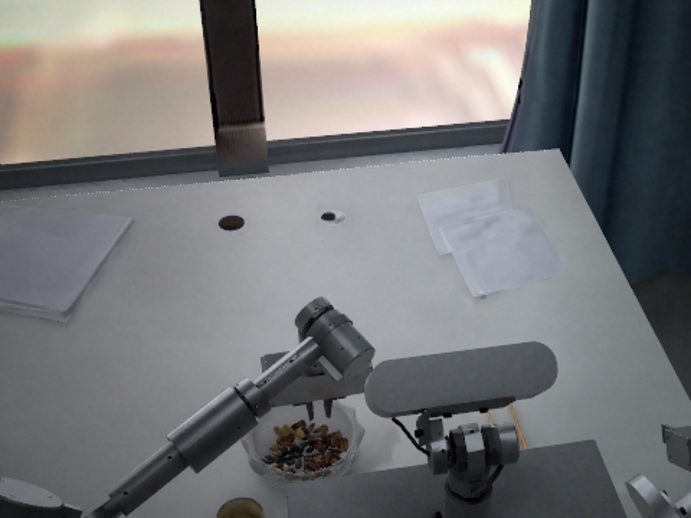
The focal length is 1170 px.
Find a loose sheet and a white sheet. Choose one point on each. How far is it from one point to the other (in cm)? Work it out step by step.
Loose sheet: at (506, 268), depth ≈ 217.5 cm
White sheet: at (480, 194), depth ≈ 235.3 cm
Gap in the image plane ≈ 15.3 cm
Depth gap = 235.3 - 217.5 = 17.8 cm
Distance = √(gap in the image plane² + depth gap²) = √(15.3² + 17.8²) = 23.5 cm
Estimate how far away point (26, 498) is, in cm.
98.4
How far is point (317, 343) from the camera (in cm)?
144.5
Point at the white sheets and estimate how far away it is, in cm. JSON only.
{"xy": [53, 242], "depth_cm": 217.9}
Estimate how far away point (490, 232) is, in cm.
225.7
